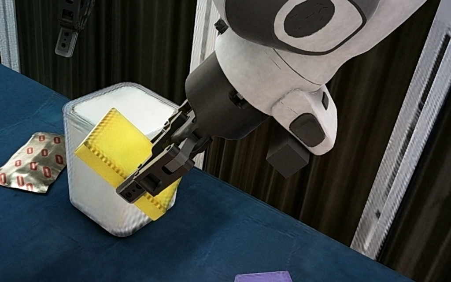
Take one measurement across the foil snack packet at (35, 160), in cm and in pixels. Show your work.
Physical size ≈ 9.0 cm
Endpoints: (10, 157), (66, 165)
Apparent size = √((66 - 10)² + (165 - 157)²) = 57 px
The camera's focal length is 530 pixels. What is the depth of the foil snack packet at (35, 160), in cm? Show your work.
Depth = focal length × physical size / apparent size = 530 × 9.0 / 57 = 83.7 cm
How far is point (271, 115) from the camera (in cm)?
43.7
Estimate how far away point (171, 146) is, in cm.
43.9
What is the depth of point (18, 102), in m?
1.033
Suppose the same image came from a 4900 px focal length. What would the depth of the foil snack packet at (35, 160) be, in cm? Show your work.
Depth = focal length × physical size / apparent size = 4900 × 9.0 / 57 = 773.7 cm
